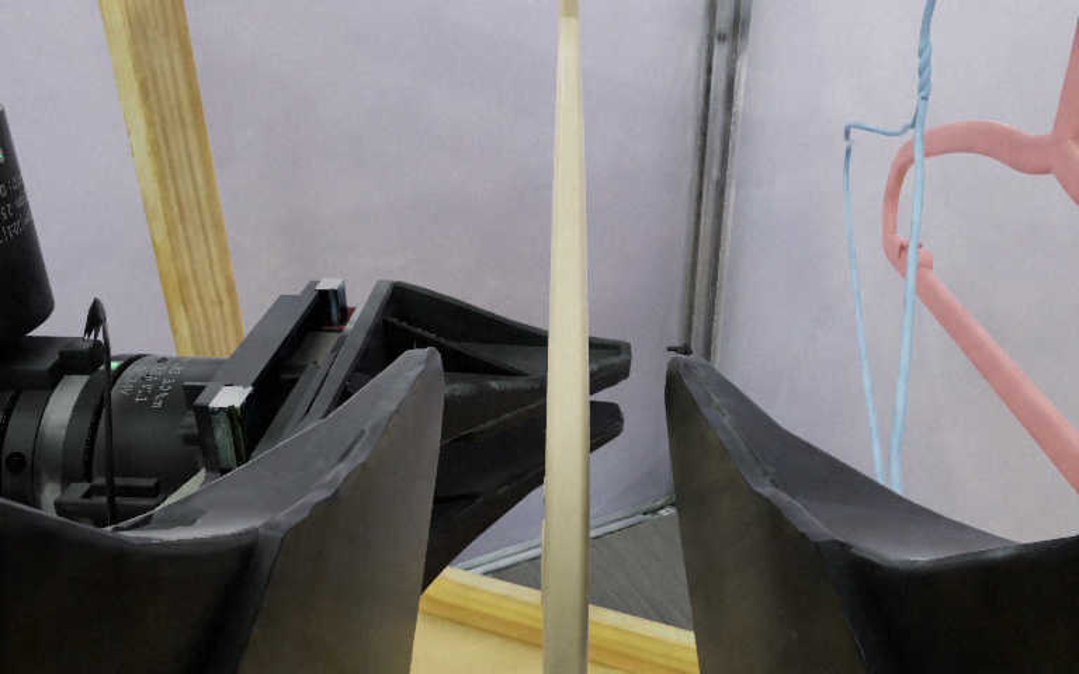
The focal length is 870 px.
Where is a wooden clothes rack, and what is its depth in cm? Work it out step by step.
Position in the image: (203, 253)
Edge pixels: (138, 183), (214, 167)
Apparent size = sqrt((214 - 138)**2 + (183 - 167)**2) = 78 px
True size ~ 4.8 cm
Distance from the camera = focal length * true size / apparent size = 870 * 4.8 / 78 = 53.5 cm
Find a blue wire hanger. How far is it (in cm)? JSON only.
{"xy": [902, 378], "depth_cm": 28.2}
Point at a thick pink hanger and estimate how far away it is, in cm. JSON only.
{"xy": [1027, 398], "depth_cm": 36.2}
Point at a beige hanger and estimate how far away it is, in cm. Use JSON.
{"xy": [566, 605], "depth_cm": 12.5}
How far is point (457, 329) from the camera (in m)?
0.271
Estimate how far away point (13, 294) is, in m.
0.213
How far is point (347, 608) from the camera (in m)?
0.093
